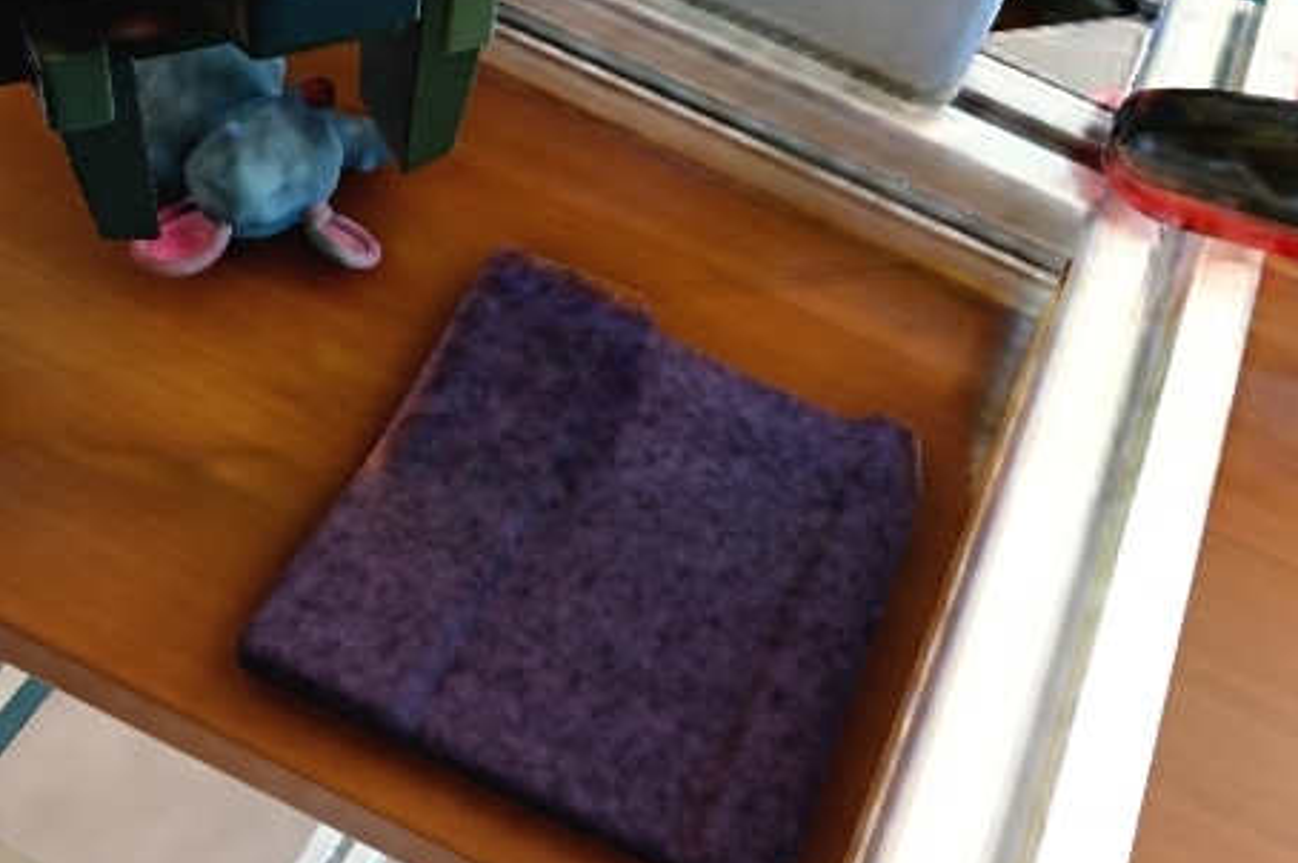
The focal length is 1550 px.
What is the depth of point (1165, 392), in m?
0.312
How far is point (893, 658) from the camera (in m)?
0.304
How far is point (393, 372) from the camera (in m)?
0.322
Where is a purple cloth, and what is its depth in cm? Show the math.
Position in the image: (670, 535)
Endpoints: (374, 450), (857, 682)
Span in the image = sqrt((857 - 374)^2 + (682 - 450)^2) = 536 px
Actual span: about 10.1 cm
Distance from the camera = focal length * actual span / span in the image = 1550 * 10.1 / 536 = 29.2 cm
